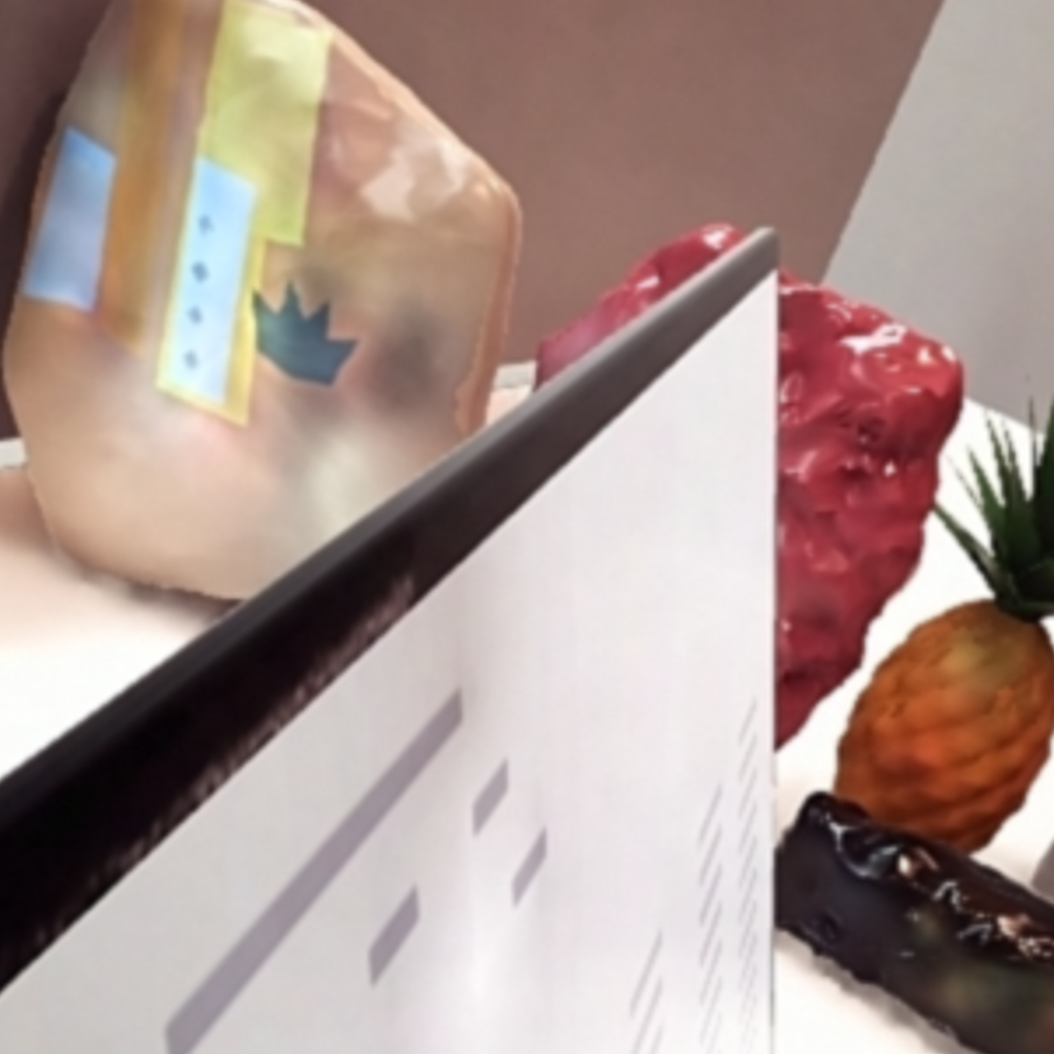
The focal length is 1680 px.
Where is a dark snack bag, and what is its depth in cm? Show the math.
Location: (975, 929)
Edge pixels: (900, 1003), (980, 863)
Size in pixels = sqrt((980 - 900)**2 + (1003 - 863)**2) = 161 px
Physical size ~ 5.7 cm
Depth = focal length * physical size / size in pixels = 1680 * 5.7 / 161 = 59.5 cm
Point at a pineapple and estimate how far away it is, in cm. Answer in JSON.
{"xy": [926, 751], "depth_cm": 62.9}
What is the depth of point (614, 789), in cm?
23.2
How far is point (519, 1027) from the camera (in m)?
0.190
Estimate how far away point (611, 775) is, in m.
0.229
